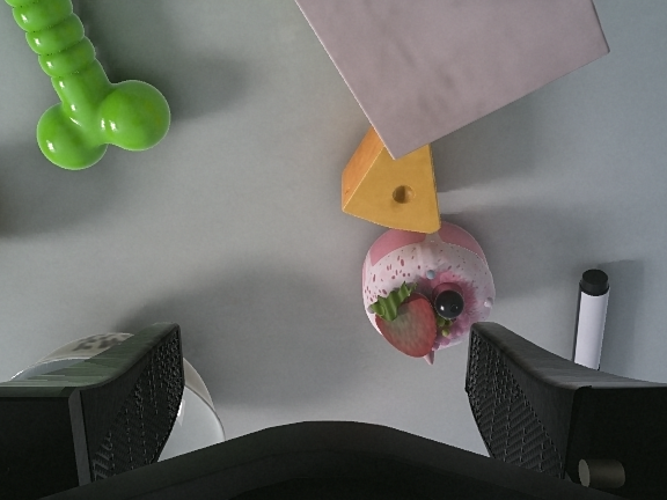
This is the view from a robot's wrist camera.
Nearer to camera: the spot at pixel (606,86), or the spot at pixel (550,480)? The spot at pixel (550,480).
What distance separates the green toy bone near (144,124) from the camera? 27.0cm.
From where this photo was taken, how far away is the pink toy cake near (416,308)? 31.0cm.
